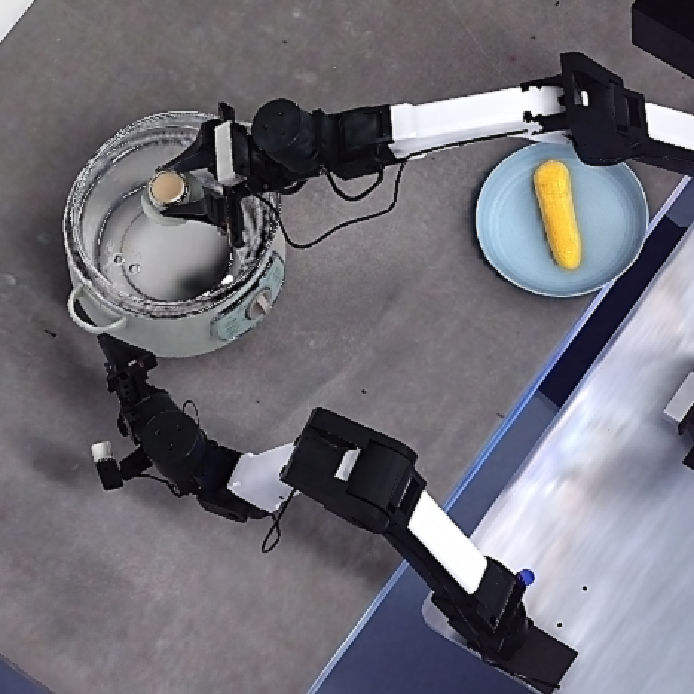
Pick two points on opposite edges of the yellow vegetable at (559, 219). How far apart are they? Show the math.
Physical size ≈ 13.1 cm
Opposite edges: (548, 162), (569, 270)
Apparent size = √((569 − 548)² + (270 − 162)²) = 110 px
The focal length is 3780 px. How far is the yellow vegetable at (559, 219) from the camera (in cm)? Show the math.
Depth = focal length × physical size ÷ apparent size = 3780 × 13.1 ÷ 110 = 450.2 cm
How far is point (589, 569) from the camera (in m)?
4.179
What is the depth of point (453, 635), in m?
4.173
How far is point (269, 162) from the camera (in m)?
4.103
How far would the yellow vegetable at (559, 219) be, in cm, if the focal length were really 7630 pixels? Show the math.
Depth = focal length × physical size ÷ apparent size = 7630 × 13.1 ÷ 110 = 908.7 cm
